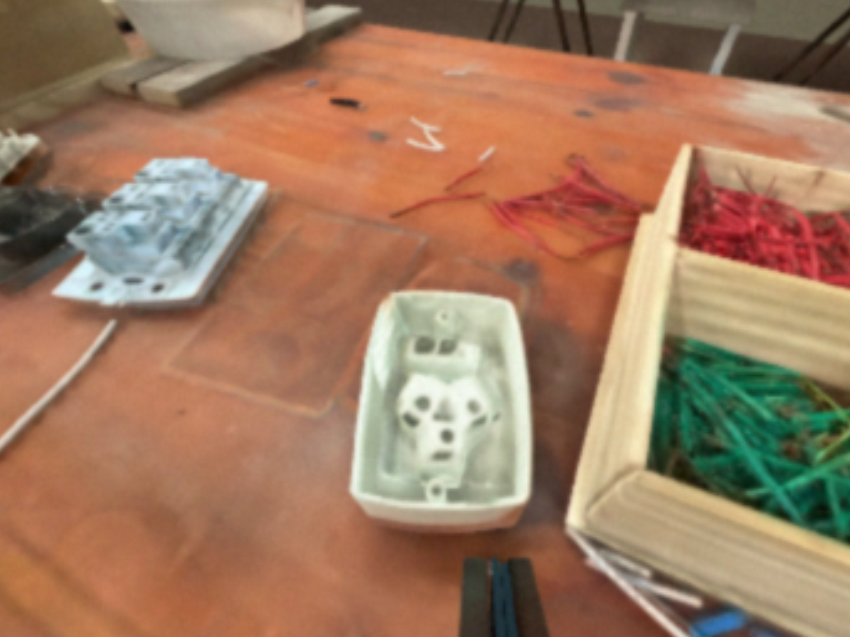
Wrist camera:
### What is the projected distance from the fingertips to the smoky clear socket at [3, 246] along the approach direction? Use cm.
Estimated 12cm.

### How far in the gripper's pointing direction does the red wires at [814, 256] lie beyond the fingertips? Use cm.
Approx. 6cm.

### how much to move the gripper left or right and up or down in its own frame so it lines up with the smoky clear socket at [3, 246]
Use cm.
Go 26cm left and 10cm up.

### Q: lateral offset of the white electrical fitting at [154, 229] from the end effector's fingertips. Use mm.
Should be 168mm left.

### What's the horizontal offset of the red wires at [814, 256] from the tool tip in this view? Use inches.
My estimate is 5in right.

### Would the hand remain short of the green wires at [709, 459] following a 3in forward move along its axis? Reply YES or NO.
NO.

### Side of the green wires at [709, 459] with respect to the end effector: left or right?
Right, I think.

